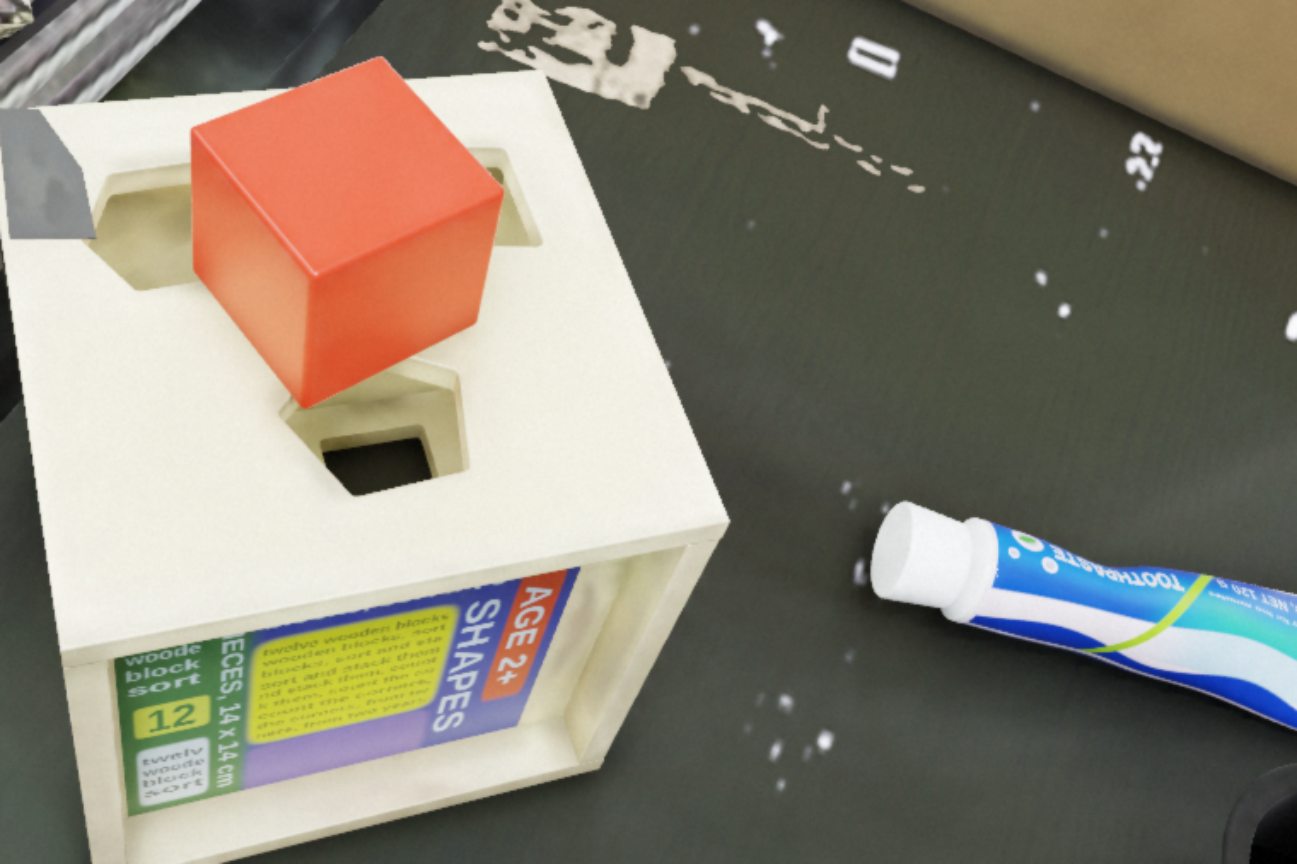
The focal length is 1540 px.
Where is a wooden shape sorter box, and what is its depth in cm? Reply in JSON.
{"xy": [219, 738], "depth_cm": 37.5}
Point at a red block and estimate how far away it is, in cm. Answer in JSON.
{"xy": [350, 190], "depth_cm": 30.6}
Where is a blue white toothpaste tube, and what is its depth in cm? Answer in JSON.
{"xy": [1258, 654], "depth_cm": 48.5}
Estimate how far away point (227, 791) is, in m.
0.40
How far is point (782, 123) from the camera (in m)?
0.62
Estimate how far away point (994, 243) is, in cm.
60.9
